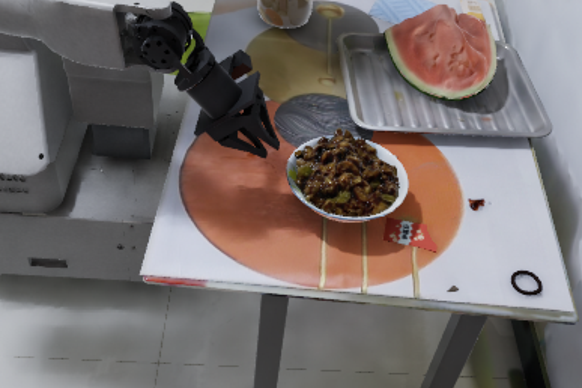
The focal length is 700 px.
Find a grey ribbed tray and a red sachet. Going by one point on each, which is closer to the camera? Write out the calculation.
Grey ribbed tray: pixel (519, 110), depth ≈ 128.9 cm
Red sachet: pixel (418, 235), depth ≈ 103.7 cm
Depths: 103.7 < 128.9
Closer: red sachet
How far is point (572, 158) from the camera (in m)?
1.42
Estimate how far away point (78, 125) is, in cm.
148.3
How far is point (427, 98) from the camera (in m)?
1.28
